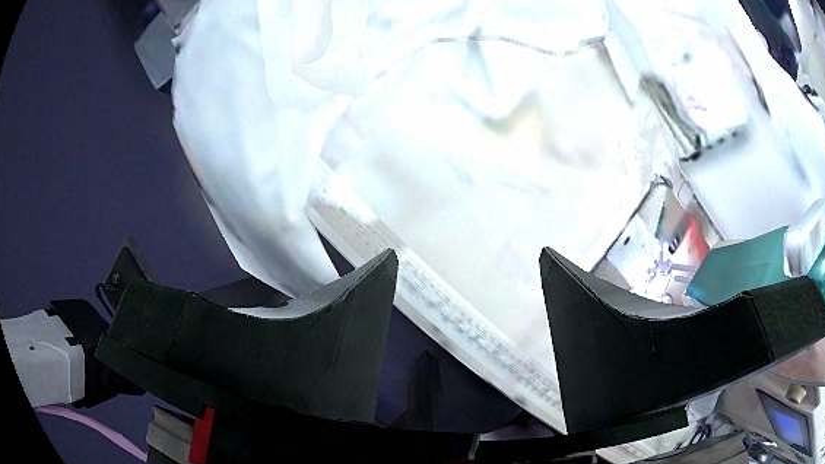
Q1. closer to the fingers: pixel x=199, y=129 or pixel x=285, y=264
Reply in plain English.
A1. Pixel x=285, y=264 sits closer.

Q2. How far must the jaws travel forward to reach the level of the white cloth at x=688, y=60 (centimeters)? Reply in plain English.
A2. Approximately 24.1 cm.

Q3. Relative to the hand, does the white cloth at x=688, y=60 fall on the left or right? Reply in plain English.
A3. Right for the white cloth at x=688, y=60.

